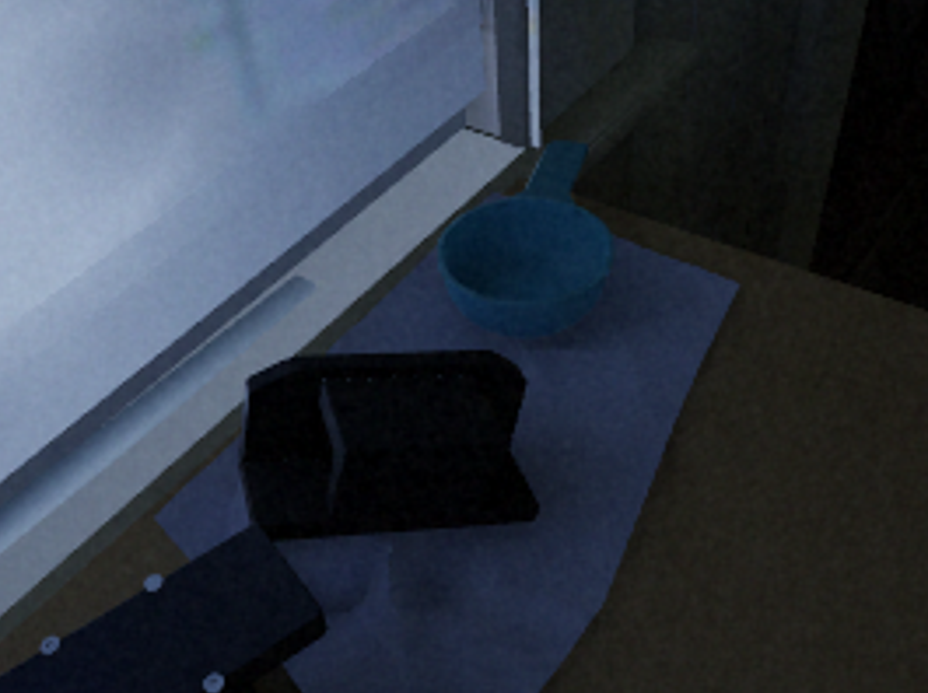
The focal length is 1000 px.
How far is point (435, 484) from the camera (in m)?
0.326
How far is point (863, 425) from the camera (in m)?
0.362
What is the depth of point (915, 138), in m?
1.454
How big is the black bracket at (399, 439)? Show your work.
Actual span ≈ 10.0 cm
Endpoints: (238, 452), (514, 431)
Apparent span = √((514 − 238)² + (452 − 431)²) = 277 px
